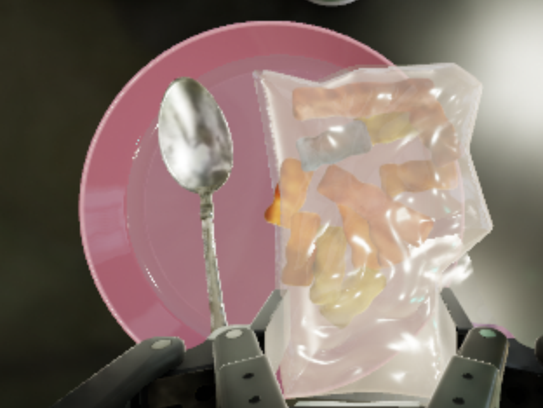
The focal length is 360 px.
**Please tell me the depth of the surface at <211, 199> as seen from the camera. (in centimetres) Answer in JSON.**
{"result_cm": 20.3}

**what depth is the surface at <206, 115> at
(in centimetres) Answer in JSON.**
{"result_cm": 19.9}

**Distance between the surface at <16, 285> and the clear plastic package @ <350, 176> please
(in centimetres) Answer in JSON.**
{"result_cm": 20.4}

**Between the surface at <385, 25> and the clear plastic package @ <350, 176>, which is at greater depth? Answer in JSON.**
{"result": "surface at <385, 25>"}

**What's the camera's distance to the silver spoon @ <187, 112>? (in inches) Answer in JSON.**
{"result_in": 7.9}

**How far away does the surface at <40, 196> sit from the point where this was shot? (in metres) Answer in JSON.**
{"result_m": 0.236}

